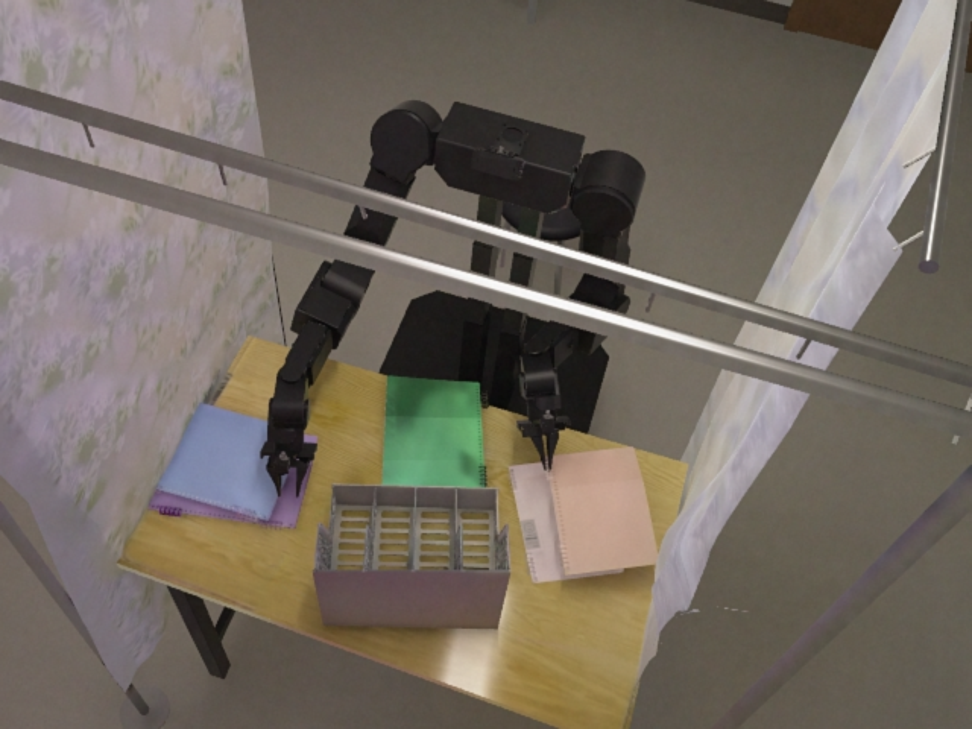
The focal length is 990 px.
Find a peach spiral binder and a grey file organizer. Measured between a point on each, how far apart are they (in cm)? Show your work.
Peach spiral binder: at (586, 503), depth ≈ 193.3 cm
Grey file organizer: at (342, 597), depth ≈ 172.5 cm
Gap across the image ≈ 46.8 cm
Depth gap = 193.3 - 172.5 = 20.8 cm
Straight-line distance = sqrt(gap across the image^2 + depth gap^2) = sqrt(46.8^2 + 20.8^2) = 51.2 cm
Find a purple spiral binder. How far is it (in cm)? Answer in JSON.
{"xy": [292, 506], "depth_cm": 197.8}
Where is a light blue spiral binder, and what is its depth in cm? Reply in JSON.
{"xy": [217, 456], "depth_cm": 202.2}
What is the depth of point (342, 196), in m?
0.80
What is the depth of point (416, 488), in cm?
193.3
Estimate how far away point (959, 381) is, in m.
0.74
